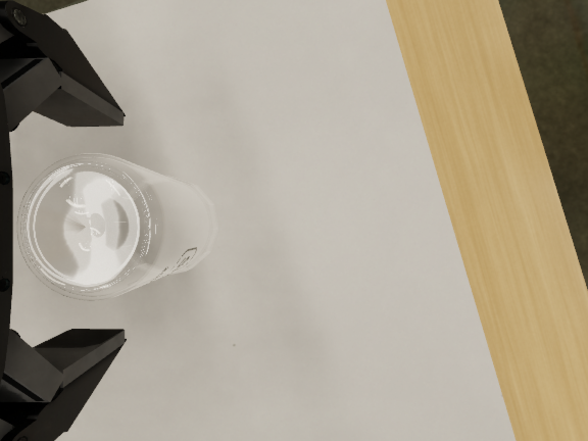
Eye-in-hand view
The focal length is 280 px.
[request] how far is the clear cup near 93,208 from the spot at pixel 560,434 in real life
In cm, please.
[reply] 38.9 cm
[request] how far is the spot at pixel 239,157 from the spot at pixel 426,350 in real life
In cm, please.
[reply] 21.3 cm
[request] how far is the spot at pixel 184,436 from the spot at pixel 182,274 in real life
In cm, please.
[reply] 13.1 cm
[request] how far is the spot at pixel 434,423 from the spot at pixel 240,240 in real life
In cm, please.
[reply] 21.0 cm
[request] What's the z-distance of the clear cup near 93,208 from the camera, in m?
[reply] 0.127 m
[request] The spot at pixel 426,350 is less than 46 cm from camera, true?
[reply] yes
